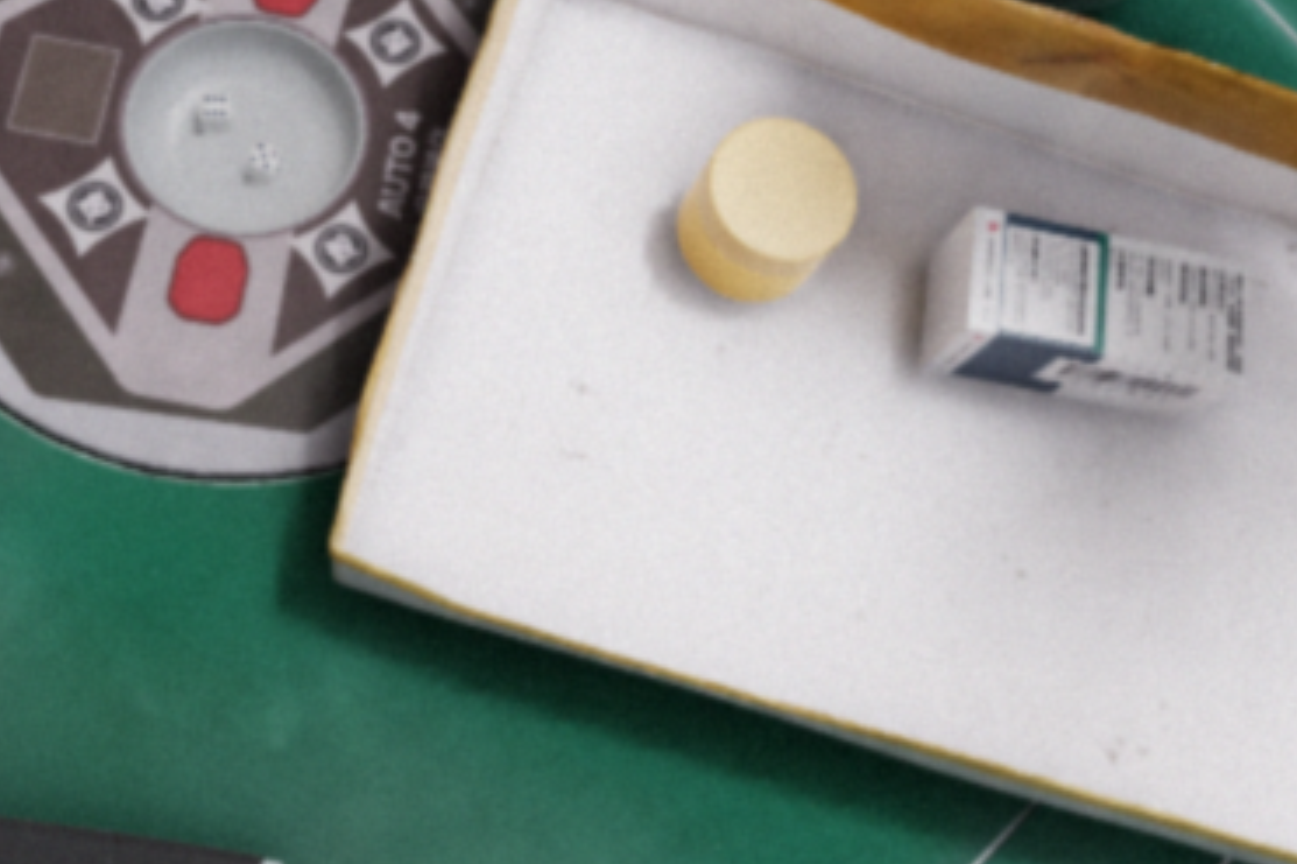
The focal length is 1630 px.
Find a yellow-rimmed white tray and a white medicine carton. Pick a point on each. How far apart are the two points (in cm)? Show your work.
Yellow-rimmed white tray: pixel (557, 362), depth ≈ 42.9 cm
White medicine carton: pixel (1127, 351), depth ≈ 41.9 cm
Gap in the image plane ≈ 14.7 cm
Depth gap = 42.9 - 41.9 = 1.0 cm
Total distance = sqrt(gap in the image plane^2 + depth gap^2) = sqrt(14.7^2 + 1.0^2) = 14.7 cm
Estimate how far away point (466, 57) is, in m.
0.45
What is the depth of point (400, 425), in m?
0.42
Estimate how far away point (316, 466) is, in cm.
41.4
